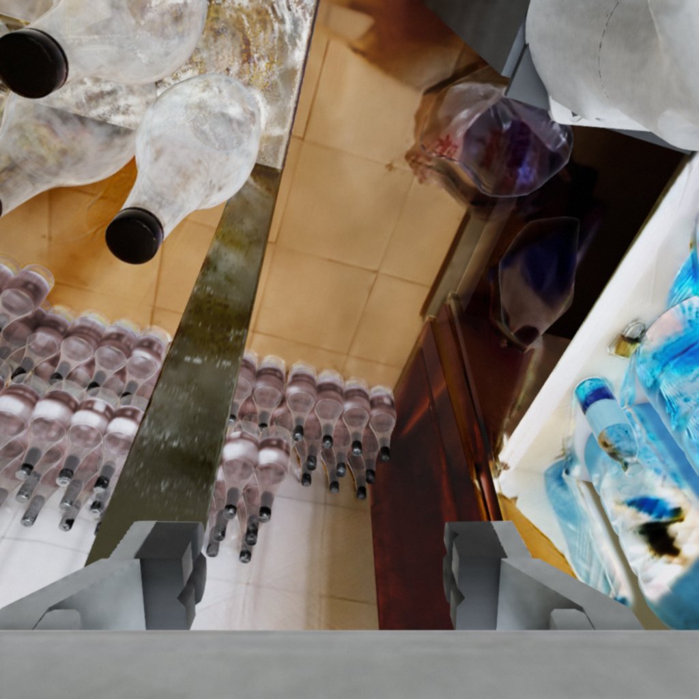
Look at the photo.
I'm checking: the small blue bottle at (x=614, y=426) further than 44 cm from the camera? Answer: Yes
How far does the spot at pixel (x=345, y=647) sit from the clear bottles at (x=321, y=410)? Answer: About 176.8 cm
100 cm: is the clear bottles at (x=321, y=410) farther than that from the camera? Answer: Yes
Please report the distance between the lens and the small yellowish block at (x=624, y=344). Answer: About 102.9 cm
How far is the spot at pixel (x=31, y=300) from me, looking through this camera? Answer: About 164.0 cm
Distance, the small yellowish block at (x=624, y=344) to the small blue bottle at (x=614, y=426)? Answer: About 14.9 cm
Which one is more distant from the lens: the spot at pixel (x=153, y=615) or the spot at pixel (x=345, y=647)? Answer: The spot at pixel (x=153, y=615)
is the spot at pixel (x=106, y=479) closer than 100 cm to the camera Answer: No
